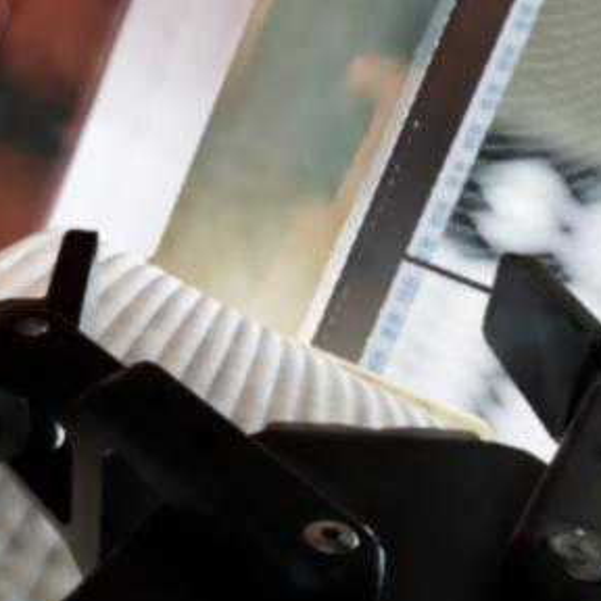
Judging by eye, the spot at (x=53, y=159) is 33.9 centimeters from the camera.
Measured from the camera, the spot at (x=241, y=188) is 90.0 centimeters away.
The segment joining the spot at (x=241, y=188) and the spot at (x=470, y=531) has a length of 83.3 centimeters.
